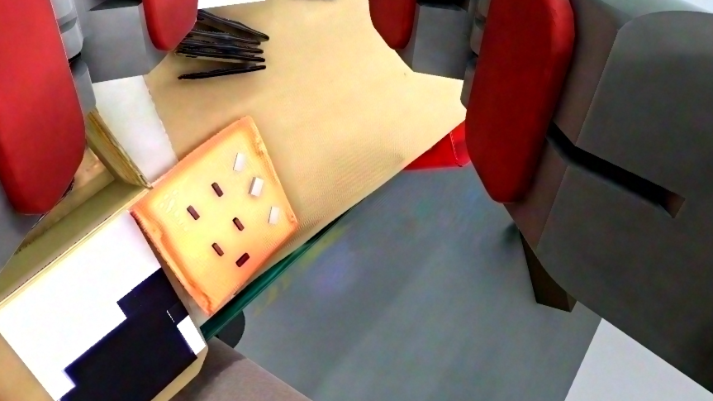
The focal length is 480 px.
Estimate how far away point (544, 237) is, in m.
0.061
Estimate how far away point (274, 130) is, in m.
0.557
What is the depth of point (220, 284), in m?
0.493
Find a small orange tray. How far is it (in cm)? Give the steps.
Location: (229, 240)
Opposite edges: (165, 261), (277, 176)
Apparent span = sqrt((277 - 165)^2 + (261 - 176)^2) = 141 px
Actual span: about 14.7 cm
Distance from the camera = focal length * actual span / apparent span = 480 * 14.7 / 141 = 50.0 cm
